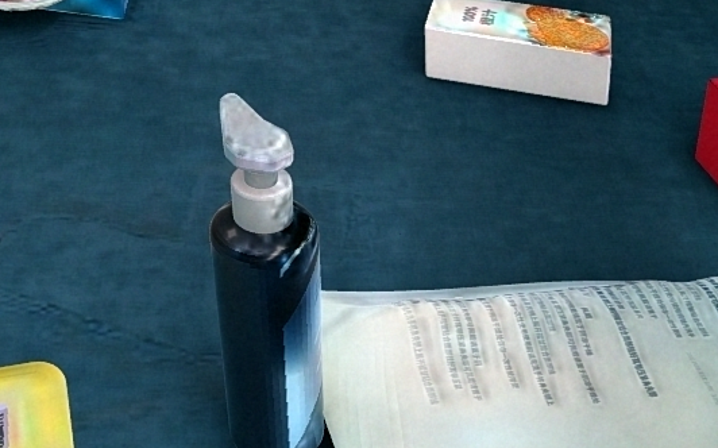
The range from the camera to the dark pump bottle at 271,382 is 0.551 m.
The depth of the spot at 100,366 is 0.635 m.
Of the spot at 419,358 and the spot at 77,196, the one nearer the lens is the spot at 419,358.
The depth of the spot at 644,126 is 0.845 m.
